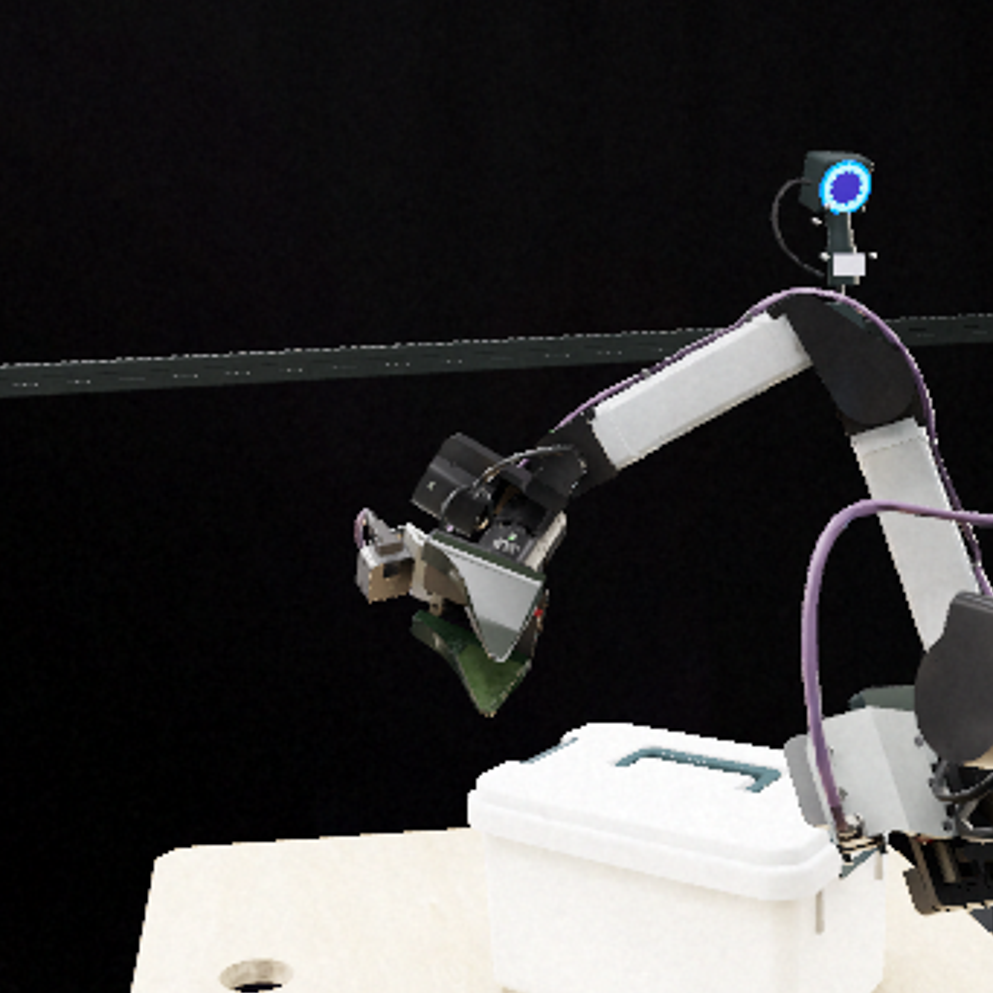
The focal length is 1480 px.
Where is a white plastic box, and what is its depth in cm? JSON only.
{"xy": [573, 947], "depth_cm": 94.0}
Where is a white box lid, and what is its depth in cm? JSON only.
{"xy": [657, 808], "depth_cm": 91.7}
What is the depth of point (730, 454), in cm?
239.2
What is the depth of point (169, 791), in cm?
221.5
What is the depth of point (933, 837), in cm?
69.3
